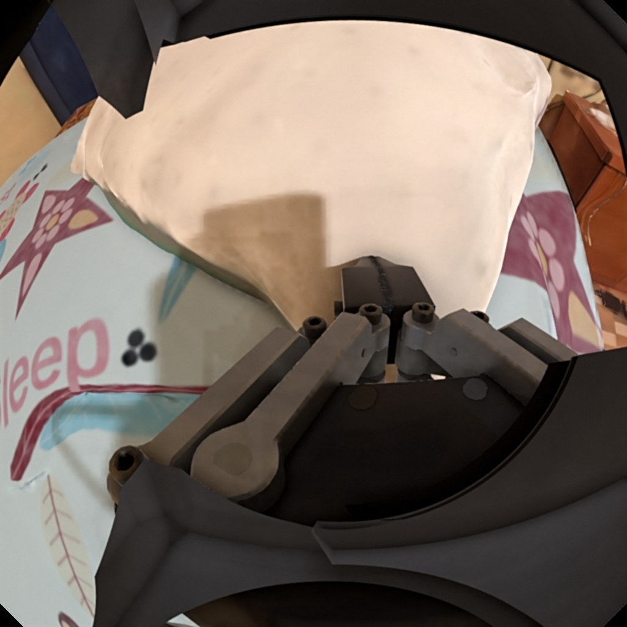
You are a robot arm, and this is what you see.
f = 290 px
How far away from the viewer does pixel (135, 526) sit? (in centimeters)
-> 1.2 centimeters
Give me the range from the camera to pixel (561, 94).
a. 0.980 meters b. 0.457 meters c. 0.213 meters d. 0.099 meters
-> b.
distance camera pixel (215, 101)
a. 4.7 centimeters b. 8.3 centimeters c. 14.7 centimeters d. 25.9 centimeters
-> c.
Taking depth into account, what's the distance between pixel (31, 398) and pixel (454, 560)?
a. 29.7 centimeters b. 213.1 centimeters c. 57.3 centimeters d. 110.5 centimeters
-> a.
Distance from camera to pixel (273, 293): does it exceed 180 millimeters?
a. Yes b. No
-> b.
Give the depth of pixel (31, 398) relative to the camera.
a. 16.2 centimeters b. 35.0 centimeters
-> a.
